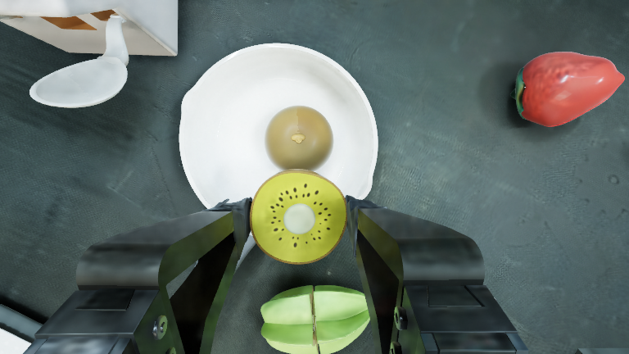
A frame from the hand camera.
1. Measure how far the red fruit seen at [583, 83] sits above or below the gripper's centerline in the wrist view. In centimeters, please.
The TCP, moving up or down in the tool frame to center on the red fruit seen at [583, 83], needs to go 5.1 cm up.
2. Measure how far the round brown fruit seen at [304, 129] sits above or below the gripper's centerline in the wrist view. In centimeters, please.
The TCP, moving up or down in the tool frame to center on the round brown fruit seen at [304, 129], needs to go 2.6 cm up.
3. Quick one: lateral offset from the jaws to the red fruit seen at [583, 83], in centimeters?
Relative to the jaws, the side-to-side position of the red fruit seen at [583, 83] is 15.8 cm to the right.
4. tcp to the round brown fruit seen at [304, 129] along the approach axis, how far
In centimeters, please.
The remaining forward travel before the fingers are even with the round brown fruit seen at [304, 129] is 3.9 cm.
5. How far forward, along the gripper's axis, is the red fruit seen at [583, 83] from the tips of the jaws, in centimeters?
For the fingertips to be even with the red fruit seen at [583, 83], the arm must advance 4.3 cm.
